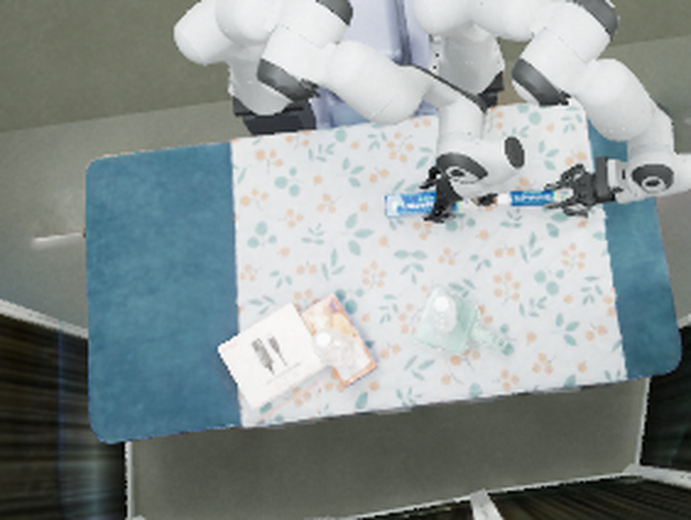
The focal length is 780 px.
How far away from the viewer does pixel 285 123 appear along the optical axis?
6.654 ft

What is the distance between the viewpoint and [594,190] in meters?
1.73

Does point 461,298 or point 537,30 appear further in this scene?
point 461,298

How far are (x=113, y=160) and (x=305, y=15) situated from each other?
0.84 meters

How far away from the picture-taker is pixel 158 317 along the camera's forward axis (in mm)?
1896

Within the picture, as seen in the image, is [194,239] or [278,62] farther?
[194,239]

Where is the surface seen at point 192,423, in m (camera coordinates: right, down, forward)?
(-0.348, 0.373, 1.826)

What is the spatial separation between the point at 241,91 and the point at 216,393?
71.7 centimetres

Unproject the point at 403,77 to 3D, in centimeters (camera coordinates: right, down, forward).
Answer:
(10.3, -32.7, 140.3)

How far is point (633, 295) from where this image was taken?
1.77 meters

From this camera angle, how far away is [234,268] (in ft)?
6.24

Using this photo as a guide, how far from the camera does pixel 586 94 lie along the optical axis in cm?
134.5

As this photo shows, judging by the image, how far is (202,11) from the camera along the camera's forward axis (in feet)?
5.30

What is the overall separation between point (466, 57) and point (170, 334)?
94.0 centimetres

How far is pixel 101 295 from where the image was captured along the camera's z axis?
1927mm

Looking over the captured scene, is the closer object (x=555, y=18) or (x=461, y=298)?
(x=555, y=18)

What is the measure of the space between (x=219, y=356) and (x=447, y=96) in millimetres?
799
